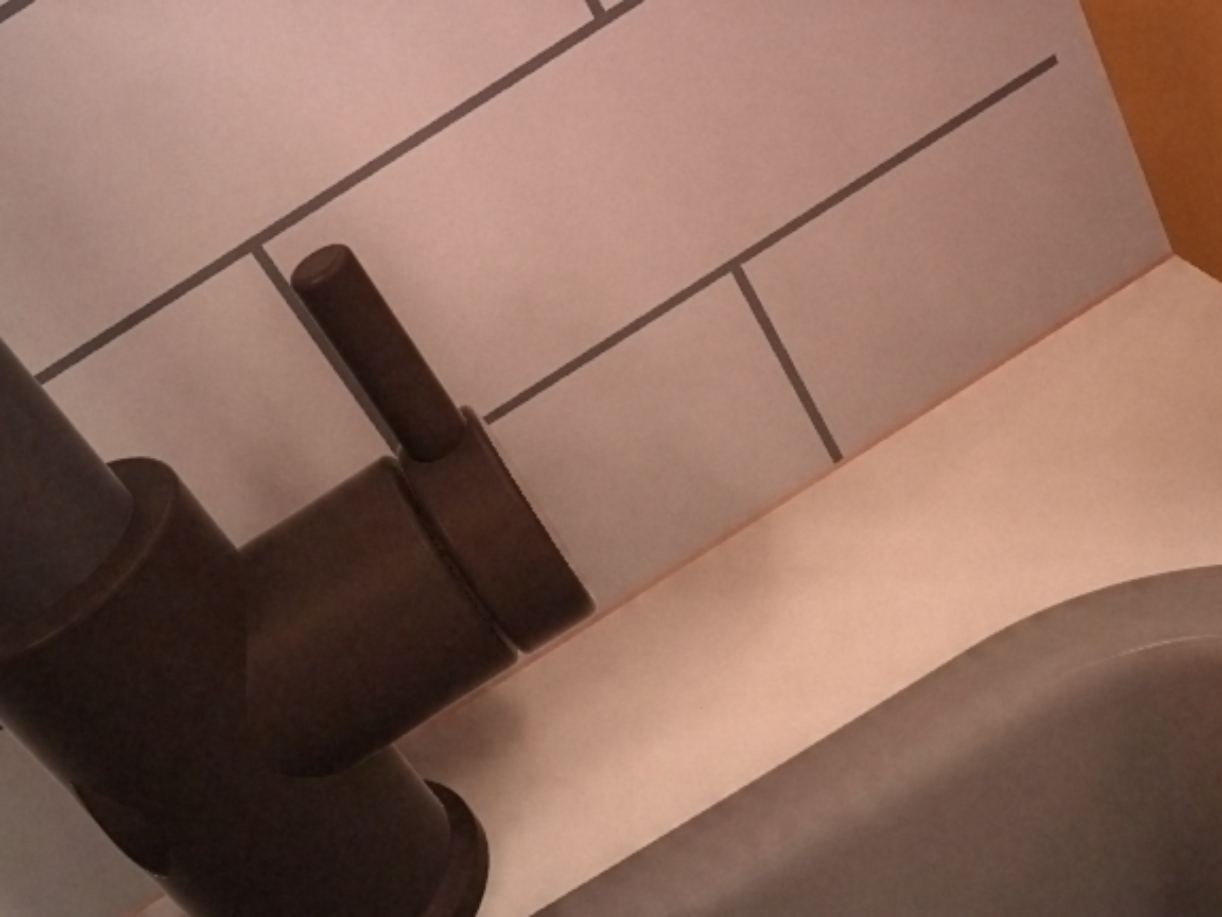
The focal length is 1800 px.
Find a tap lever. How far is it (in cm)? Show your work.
Position in the image: (514, 535)
Endpoints: (318, 248), (561, 636)
Size in the image = √((561 − 318)² + (636 − 248)²) = 458 px
Real size ≈ 5.1 cm
Distance from the camera = focal length × real size / size in the image = 1800 × 5.1 / 458 = 20.0 cm
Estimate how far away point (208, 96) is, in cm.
20.6
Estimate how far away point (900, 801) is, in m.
0.200
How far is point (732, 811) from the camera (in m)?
0.205
